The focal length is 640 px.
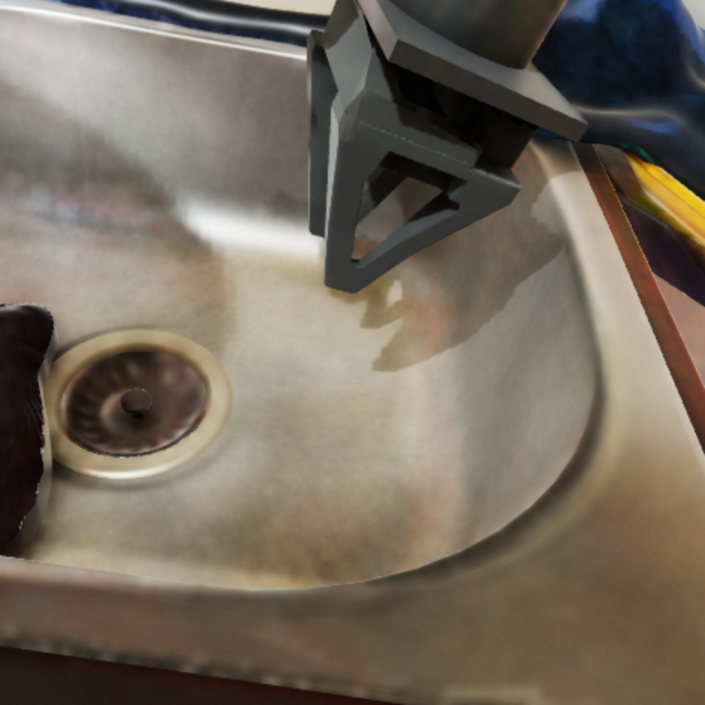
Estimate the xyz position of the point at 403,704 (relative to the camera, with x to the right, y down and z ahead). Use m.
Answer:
(0.010, 0.072, 0.130)

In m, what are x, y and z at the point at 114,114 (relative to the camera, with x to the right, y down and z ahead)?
(-0.149, -0.149, 0.397)

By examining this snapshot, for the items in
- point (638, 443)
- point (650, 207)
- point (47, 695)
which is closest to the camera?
point (47, 695)

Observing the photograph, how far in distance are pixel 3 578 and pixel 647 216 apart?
306mm

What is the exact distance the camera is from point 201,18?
37.3 cm

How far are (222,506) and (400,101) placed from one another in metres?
0.201

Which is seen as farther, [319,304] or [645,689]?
[319,304]

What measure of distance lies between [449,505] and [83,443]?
18.4 cm

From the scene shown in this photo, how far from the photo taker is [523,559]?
0.506 ft

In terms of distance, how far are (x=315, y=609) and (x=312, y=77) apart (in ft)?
0.606

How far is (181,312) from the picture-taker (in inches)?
15.43

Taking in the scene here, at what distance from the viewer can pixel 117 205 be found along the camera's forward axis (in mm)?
425

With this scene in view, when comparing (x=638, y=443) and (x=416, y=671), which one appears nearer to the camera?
(x=416, y=671)

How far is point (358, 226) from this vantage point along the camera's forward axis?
426 mm

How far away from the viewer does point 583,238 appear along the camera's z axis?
26.1 cm

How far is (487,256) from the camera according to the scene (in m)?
0.348

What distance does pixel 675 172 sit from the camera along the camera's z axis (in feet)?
0.969
